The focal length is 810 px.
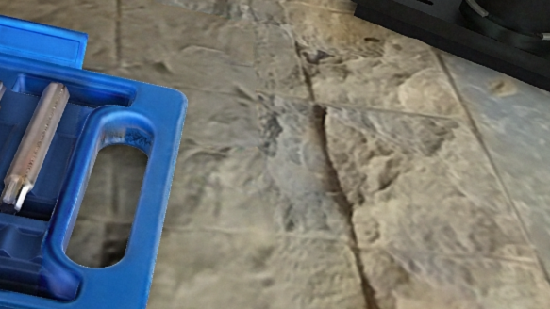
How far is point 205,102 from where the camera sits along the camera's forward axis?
0.40m

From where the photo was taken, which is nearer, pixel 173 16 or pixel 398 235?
pixel 398 235

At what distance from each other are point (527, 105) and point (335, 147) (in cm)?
14.1

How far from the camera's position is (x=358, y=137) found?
1.338 feet

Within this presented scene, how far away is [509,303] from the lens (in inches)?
13.52

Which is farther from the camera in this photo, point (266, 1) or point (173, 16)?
point (266, 1)

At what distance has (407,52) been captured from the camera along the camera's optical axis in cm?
49.3

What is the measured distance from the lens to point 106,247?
31.3 cm

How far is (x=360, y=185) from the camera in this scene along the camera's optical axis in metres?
0.38

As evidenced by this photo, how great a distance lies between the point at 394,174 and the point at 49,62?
0.552 feet

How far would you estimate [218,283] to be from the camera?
1.028ft

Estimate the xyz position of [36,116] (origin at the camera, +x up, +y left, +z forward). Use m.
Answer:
(0.015, 0.095, 0.318)

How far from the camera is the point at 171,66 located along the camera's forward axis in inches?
16.55

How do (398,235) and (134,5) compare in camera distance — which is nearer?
(398,235)

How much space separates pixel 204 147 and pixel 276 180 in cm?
3.7

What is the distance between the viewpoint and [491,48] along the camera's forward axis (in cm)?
48.9

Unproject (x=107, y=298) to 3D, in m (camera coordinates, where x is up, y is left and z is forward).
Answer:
(-0.047, 0.055, 0.264)

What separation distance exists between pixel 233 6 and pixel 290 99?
91mm

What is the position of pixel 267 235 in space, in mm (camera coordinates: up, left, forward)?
(-34, 3, 342)

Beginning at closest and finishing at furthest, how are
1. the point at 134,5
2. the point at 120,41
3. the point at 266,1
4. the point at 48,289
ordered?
the point at 48,289, the point at 120,41, the point at 134,5, the point at 266,1

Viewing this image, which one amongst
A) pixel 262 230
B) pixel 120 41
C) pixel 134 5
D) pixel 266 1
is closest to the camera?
pixel 262 230

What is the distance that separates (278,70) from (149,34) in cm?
7.3

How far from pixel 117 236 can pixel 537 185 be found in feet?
0.71
